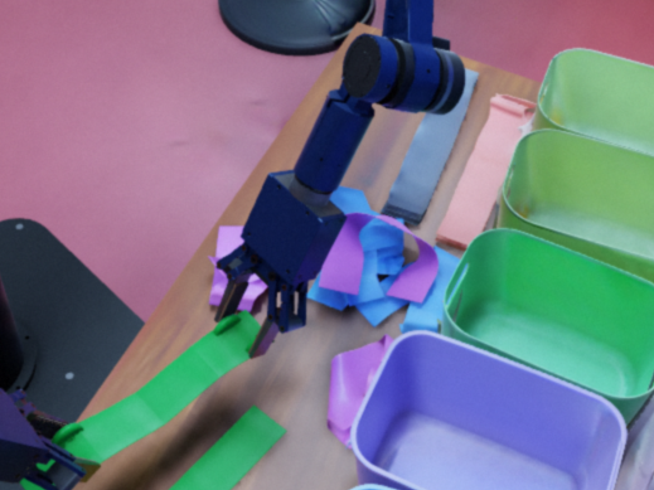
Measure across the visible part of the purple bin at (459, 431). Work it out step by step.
True span ≈ 25.5 cm
Edge pixels: (364, 399), (616, 478)
Apparent span = √((616 − 364)² + (478 − 399)²) = 264 px
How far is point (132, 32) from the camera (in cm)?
269.4
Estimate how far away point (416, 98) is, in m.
0.960
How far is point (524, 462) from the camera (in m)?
1.140
